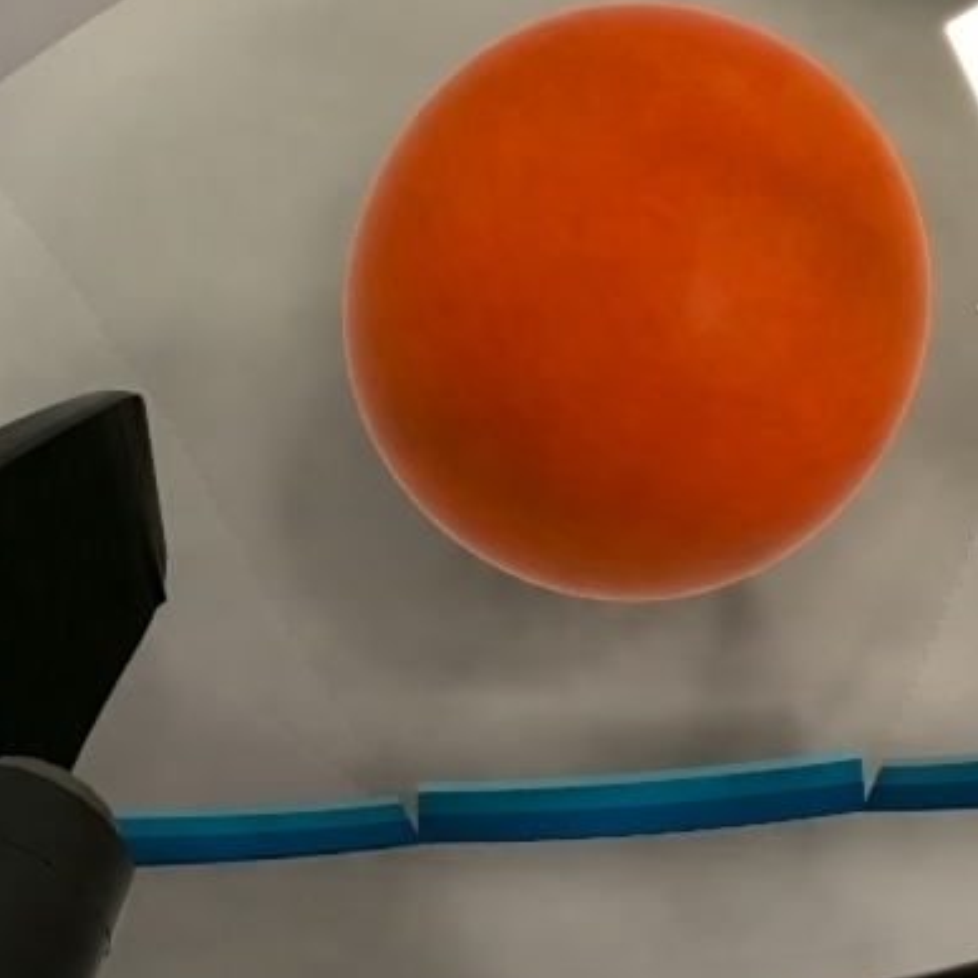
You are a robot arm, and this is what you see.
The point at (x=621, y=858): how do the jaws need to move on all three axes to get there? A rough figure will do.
right 1 centimeter, then down 8 centimeters, then forward 2 centimeters
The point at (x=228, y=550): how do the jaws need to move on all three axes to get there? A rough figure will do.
left 6 centimeters, then down 5 centimeters, then forward 7 centimeters
